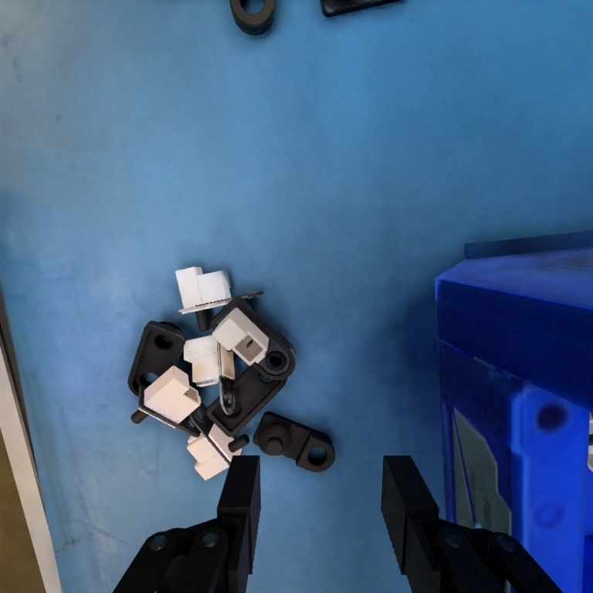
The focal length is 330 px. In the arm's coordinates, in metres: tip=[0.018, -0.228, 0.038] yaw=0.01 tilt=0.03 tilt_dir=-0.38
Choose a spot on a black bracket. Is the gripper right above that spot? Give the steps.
Black bracket: pixel (278, 427)
Going straight down, the gripper lands at: (305, 366)
Gap right in the picture ≈ -0.015 m
Gap up in the picture ≈ -0.030 m
Picture right, in the arm's axes = (cos(yaw), sin(yaw)) = (cos(0.01), sin(0.01)) = (1.000, 0.010)
Picture up, in the arm's axes = (-sin(yaw), cos(yaw)) = (-0.010, 1.000)
Move = gap right × picture right + gap up × picture up = -0.015 × (1.000, 0.010) + (-0.030) × (-0.010, 1.000) = (-0.015, -0.030) m
New position = tip + move = (0.018, -0.228) + (-0.015, -0.030) = (0.003, -0.258) m
Length of the move = √((-0.015)² + (-0.030)²) = 0.034 m
Lined up (within 0.02 m)? 0.034 ≥ 0.02, so no
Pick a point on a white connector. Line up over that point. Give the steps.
White connector: pixel (237, 327)
Going straight down, the gripper lands at: (305, 366)
Gap right in the picture ≈ -0.032 m
Gap up in the picture ≈ 0.033 m
Picture right, in the arm's axes = (cos(yaw), sin(yaw)) = (cos(0.01), sin(0.01)) = (1.000, 0.010)
Picture up, in the arm's axes = (-sin(yaw), cos(yaw)) = (-0.010, 1.000)
Move = gap right × picture right + gap up × picture up = -0.032 × (1.000, 0.010) + 0.033 × (-0.010, 1.000) = (-0.032, 0.033) m
New position = tip + move = (0.018, -0.228) + (-0.032, 0.033) = (-0.014, -0.195) m
Length of the move = √((-0.032)² + 0.033²) = 0.046 m
Lined up already (within 0.02 m)? 0.046 ≥ 0.02, so no
